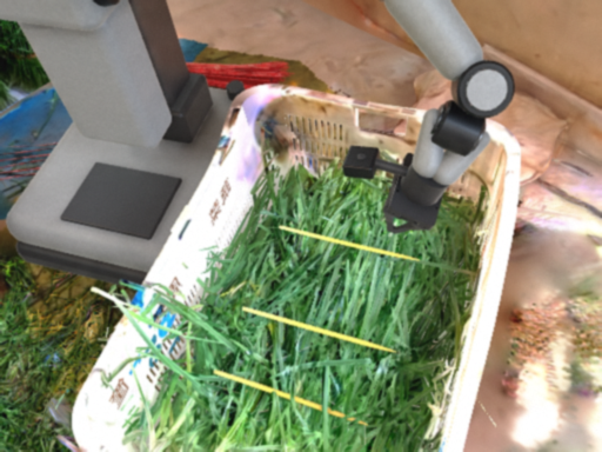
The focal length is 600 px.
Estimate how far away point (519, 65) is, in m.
1.38
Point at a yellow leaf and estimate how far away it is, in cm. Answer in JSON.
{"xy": [263, 389], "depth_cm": 85.3}
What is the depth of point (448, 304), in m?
0.95
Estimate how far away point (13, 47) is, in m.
1.59
